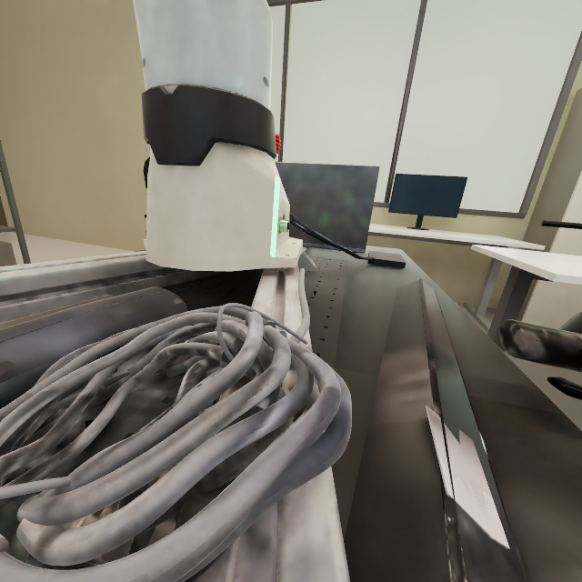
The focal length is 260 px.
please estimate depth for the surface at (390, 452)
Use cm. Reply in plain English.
13.0 centimeters.
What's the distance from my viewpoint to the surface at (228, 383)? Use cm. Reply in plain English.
Close to 6.8 centimeters.
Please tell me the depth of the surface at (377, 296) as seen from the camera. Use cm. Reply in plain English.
The camera is 37.9 centimeters from the surface at (377, 296).
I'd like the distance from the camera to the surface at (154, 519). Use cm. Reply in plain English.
4.8 centimeters.
